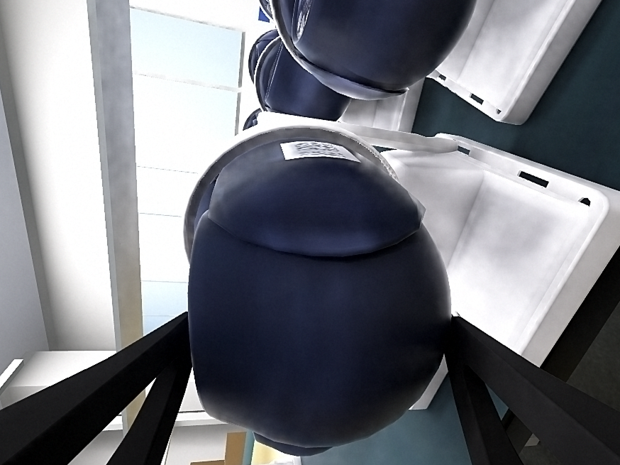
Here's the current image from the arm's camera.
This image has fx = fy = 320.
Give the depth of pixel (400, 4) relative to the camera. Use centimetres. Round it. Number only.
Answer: 13
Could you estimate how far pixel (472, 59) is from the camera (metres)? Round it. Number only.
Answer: 0.25
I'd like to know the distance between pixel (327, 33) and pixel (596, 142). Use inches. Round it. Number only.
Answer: 7
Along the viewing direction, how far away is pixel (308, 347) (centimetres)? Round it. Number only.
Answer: 8
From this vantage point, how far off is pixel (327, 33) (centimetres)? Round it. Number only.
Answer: 15
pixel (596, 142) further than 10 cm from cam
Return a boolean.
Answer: True
